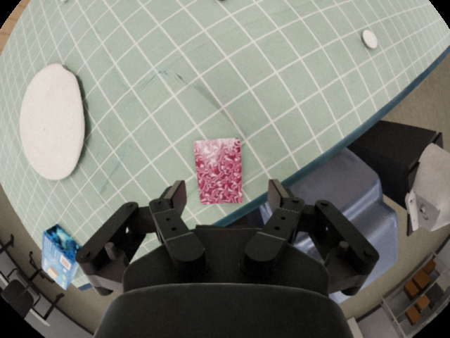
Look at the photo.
1. Confirm or deny: the pink patterned rectangle is wider than 29 millimeters. True or false?
true
2. Estimate the physical length of the pink patterned rectangle from the picture. Give it in millimeters. Tell me briefly.
around 85 millimeters
3. how far away is the pink patterned rectangle from the camera in this shot
Give it in millimeters. Tell me briefly.
Around 228 millimeters.
